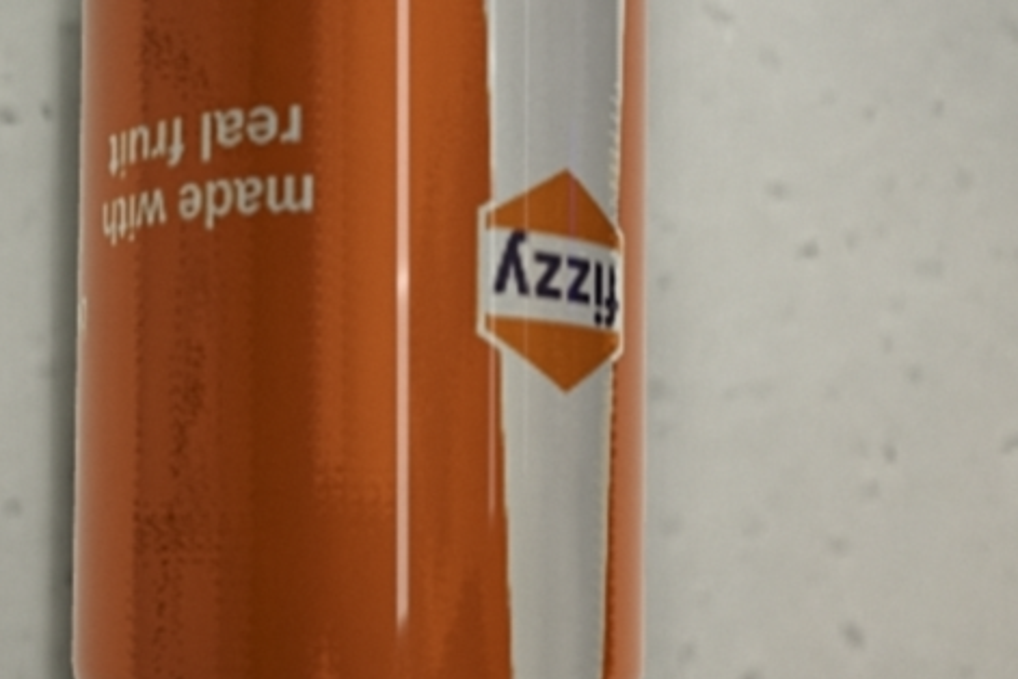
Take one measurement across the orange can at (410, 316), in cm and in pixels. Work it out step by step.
Real size ≈ 5.3 cm
Endpoints: (78, 315), (646, 318)
Size in pixels = √((646 − 78)² + (318 − 315)²) = 568 px
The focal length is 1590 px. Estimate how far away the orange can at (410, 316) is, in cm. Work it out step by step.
Distance from the camera = focal length × real size / size in pixels = 1590 × 5.3 / 568 = 14.8 cm
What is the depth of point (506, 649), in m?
0.14
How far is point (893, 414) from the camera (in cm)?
19.3
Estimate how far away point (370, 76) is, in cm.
13.5
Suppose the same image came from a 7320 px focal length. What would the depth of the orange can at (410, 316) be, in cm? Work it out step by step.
Distance from the camera = focal length × real size / size in pixels = 7320 × 5.3 / 568 = 68.3 cm
